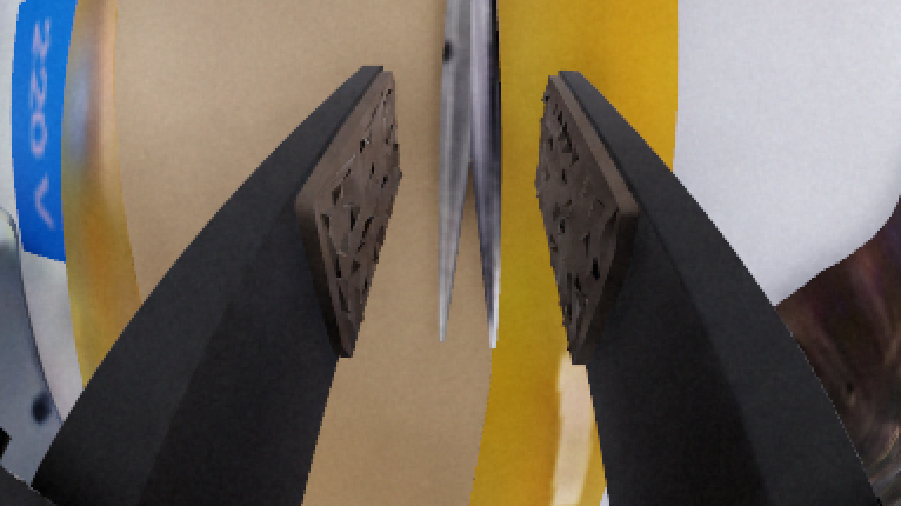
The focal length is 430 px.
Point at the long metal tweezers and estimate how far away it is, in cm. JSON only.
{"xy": [469, 114], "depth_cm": 10.8}
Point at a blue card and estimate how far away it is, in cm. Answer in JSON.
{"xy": [38, 78], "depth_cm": 11.3}
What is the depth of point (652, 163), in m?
0.044
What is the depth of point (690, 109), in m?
0.112
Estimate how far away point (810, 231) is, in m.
0.117
